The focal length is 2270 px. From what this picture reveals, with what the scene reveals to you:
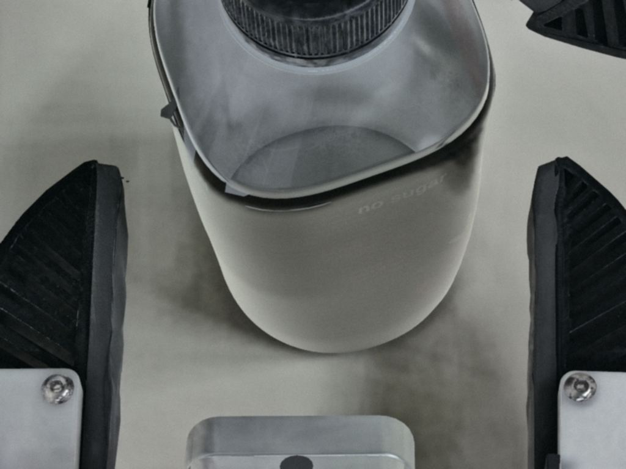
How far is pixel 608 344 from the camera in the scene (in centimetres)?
50.7

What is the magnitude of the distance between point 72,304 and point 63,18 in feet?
0.419

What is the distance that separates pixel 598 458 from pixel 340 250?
2.85 inches

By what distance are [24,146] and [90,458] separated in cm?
13.4

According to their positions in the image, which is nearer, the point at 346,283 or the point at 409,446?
the point at 409,446

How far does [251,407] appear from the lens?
571mm

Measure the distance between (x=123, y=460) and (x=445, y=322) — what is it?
0.289ft

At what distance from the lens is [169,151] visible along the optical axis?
0.598 metres

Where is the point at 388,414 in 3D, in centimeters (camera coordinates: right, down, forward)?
(1.9, 4.5, 56.9)

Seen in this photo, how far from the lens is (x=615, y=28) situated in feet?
1.164

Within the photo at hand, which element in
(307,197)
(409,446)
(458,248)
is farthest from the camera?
(458,248)

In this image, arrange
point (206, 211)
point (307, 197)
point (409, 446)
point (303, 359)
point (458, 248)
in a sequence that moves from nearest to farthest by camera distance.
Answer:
1. point (409, 446)
2. point (307, 197)
3. point (206, 211)
4. point (458, 248)
5. point (303, 359)

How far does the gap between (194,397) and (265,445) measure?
165mm

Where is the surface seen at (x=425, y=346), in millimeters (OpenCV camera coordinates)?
(28, 28, 575)

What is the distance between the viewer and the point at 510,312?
0.578m

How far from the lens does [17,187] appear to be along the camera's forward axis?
1.954 ft

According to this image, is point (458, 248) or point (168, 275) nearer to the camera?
point (458, 248)

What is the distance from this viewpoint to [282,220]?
0.474 m

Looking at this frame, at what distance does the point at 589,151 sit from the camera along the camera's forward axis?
594 millimetres

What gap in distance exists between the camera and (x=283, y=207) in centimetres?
46.7

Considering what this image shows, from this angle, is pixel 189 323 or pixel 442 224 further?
pixel 189 323

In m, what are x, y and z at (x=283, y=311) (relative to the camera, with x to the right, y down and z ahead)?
(-0.007, 0.018, 0.536)

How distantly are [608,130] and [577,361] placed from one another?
4.23 inches
